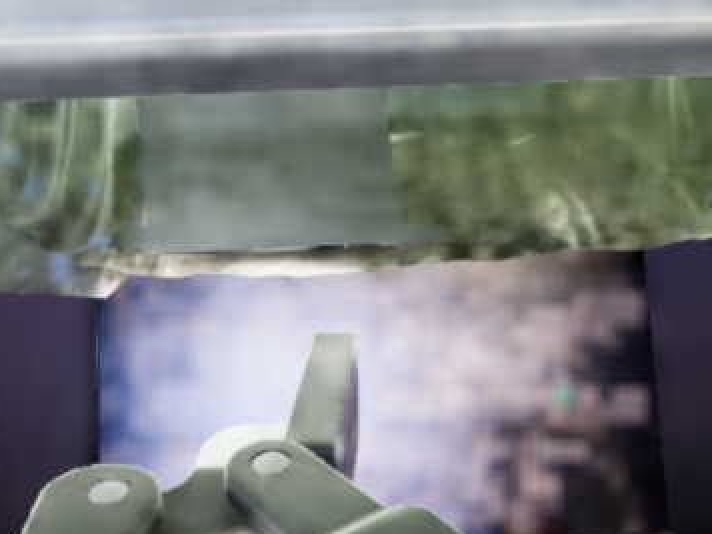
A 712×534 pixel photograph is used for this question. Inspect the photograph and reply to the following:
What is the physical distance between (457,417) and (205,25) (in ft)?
2.016

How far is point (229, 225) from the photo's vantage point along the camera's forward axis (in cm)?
50.8

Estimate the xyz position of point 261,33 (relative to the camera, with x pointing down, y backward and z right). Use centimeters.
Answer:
(-2.6, -10.5, -1.1)

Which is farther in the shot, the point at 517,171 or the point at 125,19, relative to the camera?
the point at 517,171

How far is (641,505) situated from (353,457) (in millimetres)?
595

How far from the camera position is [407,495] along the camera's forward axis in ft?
2.255

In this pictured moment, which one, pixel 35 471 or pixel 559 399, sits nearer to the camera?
pixel 35 471

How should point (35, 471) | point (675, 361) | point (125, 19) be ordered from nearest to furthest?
1. point (125, 19)
2. point (35, 471)
3. point (675, 361)

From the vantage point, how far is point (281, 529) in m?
0.104

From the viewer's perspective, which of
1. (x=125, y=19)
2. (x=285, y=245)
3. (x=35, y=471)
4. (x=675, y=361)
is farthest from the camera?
(x=675, y=361)

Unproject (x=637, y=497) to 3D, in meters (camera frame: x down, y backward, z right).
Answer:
(0.171, -0.688, 0.209)

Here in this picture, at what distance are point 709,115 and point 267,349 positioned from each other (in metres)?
0.378

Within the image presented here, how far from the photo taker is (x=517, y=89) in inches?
20.38

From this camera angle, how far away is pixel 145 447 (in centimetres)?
69.2

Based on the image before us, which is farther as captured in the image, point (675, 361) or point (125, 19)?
point (675, 361)

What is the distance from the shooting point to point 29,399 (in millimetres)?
559

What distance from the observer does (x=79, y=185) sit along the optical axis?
1.348 feet

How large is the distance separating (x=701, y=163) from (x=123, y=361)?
1.443 ft

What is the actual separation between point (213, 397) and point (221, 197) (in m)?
0.234

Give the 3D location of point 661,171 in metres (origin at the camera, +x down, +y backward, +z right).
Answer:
(-0.050, -0.482, 0.159)

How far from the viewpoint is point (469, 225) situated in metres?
0.511

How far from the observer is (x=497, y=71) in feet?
0.391

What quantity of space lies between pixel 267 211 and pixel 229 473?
15.78 inches
